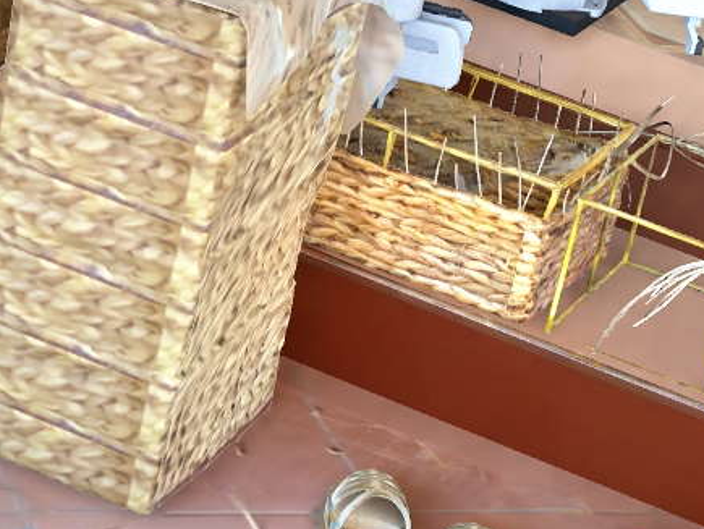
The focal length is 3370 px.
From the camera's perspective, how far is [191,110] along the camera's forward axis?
3315 mm

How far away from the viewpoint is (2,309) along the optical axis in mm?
3484

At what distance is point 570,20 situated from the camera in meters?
4.197

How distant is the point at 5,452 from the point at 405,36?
0.668m

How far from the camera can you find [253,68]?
10.726 feet

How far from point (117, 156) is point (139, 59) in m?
0.108

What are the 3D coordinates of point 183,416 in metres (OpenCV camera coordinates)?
(-0.175, 0.158, 3.502)

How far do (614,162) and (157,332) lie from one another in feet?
2.409

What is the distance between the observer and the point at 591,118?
392.0 cm

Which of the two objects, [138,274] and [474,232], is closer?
[138,274]

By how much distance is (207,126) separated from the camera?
10.872 ft

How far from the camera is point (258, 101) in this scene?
3.285 m

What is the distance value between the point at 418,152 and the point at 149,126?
2.417 feet

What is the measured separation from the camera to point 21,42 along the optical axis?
11.047 ft

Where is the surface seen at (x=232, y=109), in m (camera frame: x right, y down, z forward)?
(-0.117, -0.152, 3.305)

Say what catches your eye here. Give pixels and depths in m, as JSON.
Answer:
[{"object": "patterned sandals", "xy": [361, 505], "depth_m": 3.584}]

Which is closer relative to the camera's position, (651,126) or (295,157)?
(295,157)
